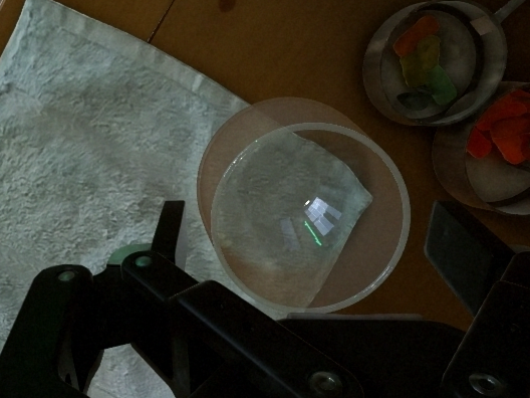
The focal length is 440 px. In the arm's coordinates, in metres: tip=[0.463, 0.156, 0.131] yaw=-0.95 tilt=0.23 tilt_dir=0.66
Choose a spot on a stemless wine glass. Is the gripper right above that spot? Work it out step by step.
Stemless wine glass: at (299, 220)
Spot straight below the gripper: (277, 176)
Offset right in the image ≈ 0.014 m
Offset up in the image ≈ -0.025 m
Image right, in the arm's axes = (cos(yaw), sin(yaw)) = (cos(-0.95), sin(-0.95)) = (0.582, -0.813)
Image up, in the arm's axes = (-sin(yaw), cos(yaw)) = (0.813, 0.582)
Move = offset right × image right + offset up × image up = 0.014 × (0.582, -0.813) + (-0.025) × (0.813, 0.582) = (-0.012, -0.026) m
Goal = tip + move = (0.463, 0.156) + (-0.012, -0.026) = (0.451, 0.130) m
Length of the move = √((-0.012)² + (-0.026)²) = 0.029 m
Lined up (within 0.02 m)? 0.029 ≥ 0.02, so no
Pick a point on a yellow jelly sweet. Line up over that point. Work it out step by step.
Yellow jelly sweet: at (431, 42)
Spot straight below the gripper: (277, 176)
Offset right in the image ≈ 0.076 m
Offset up in the image ≈ 0.071 m
Image right, in the arm's axes = (cos(yaw), sin(yaw)) = (cos(-0.95), sin(-0.95)) = (0.582, -0.813)
Image up, in the arm's axes = (-sin(yaw), cos(yaw)) = (0.813, 0.582)
Move = offset right × image right + offset up × image up = 0.076 × (0.582, -0.813) + 0.071 × (0.813, 0.582) = (0.102, -0.020) m
Goal = tip + move = (0.463, 0.156) + (0.102, -0.020) = (0.565, 0.136) m
Length of the move = √(0.102² + (-0.020)²) = 0.104 m
Lined up before moving (within 0.02 m)? 0.104 ≥ 0.02, so no
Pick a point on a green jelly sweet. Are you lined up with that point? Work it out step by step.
Green jelly sweet: at (445, 90)
Spot straight below the gripper: (277, 176)
Offset right in the image ≈ 0.090 m
Offset up in the image ≈ 0.046 m
Image right, in the arm's axes = (cos(yaw), sin(yaw)) = (cos(-0.95), sin(-0.95)) = (0.582, -0.813)
Image up, in the arm's axes = (-sin(yaw), cos(yaw)) = (0.813, 0.582)
Move = offset right × image right + offset up × image up = 0.090 × (0.582, -0.813) + 0.046 × (0.813, 0.582) = (0.090, -0.046) m
Goal = tip + move = (0.463, 0.156) + (0.090, -0.046) = (0.553, 0.110) m
Length of the move = √(0.090² + (-0.046)²) = 0.101 m
Lined up (within 0.02 m)? 0.101 ≥ 0.02, so no
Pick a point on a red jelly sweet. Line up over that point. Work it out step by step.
Red jelly sweet: at (508, 110)
Spot straight below the gripper: (277, 176)
Offset right in the image ≈ 0.123 m
Offset up in the image ≈ 0.036 m
Image right, in the arm's axes = (cos(yaw), sin(yaw)) = (cos(-0.95), sin(-0.95)) = (0.582, -0.813)
Image up, in the arm's axes = (-sin(yaw), cos(yaw)) = (0.813, 0.582)
Move = offset right × image right + offset up × image up = 0.123 × (0.582, -0.813) + 0.036 × (0.813, 0.582) = (0.101, -0.079) m
Goal = tip + move = (0.463, 0.156) + (0.101, -0.079) = (0.564, 0.077) m
Length of the move = √(0.101² + (-0.079)²) = 0.128 m
Lined up before moving (within 0.02 m)? 0.128 ≥ 0.02, so no
